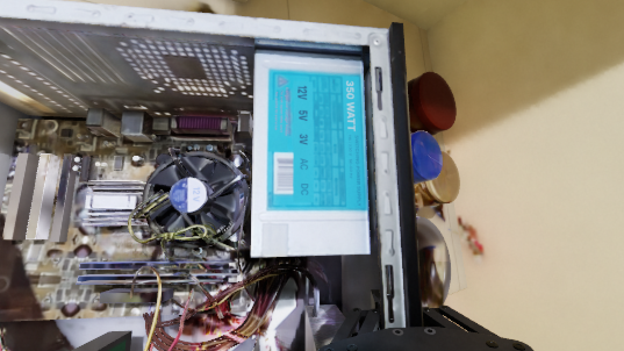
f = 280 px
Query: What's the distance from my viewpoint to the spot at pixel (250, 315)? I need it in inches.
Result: 10.7 in
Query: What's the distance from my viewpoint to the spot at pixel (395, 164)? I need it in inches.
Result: 6.7 in
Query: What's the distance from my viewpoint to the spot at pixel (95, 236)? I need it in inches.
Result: 11.6 in
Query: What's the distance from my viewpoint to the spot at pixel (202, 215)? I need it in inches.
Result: 10.5 in
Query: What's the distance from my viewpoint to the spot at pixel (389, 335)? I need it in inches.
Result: 5.0 in
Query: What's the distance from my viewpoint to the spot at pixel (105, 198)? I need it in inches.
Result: 10.9 in
